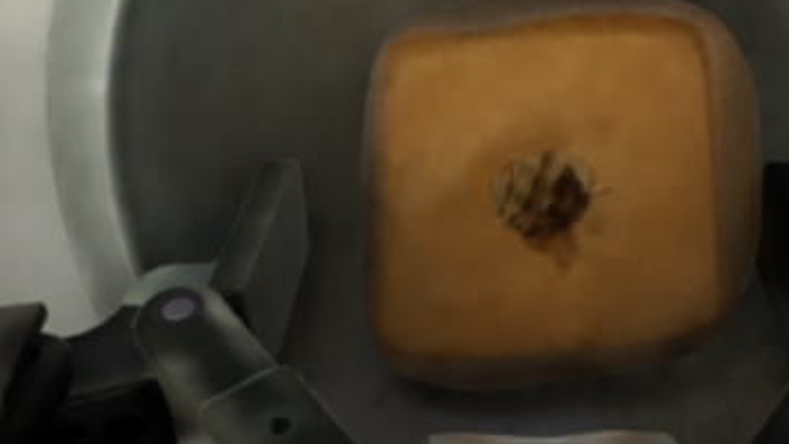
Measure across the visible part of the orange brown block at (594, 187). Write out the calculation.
Physical size ≈ 6.7 cm
Endpoints: (362, 187), (761, 187)
Apparent size = 761 - 362 = 399 px
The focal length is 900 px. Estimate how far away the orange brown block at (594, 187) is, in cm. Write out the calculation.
Depth = focal length * physical size / apparent size = 900 * 6.7 / 399 = 15.1 cm
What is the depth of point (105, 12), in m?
0.14
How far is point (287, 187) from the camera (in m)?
0.15
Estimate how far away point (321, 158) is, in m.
0.18
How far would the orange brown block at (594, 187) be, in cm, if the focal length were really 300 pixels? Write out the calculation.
Depth = focal length * physical size / apparent size = 300 * 6.7 / 399 = 5.0 cm
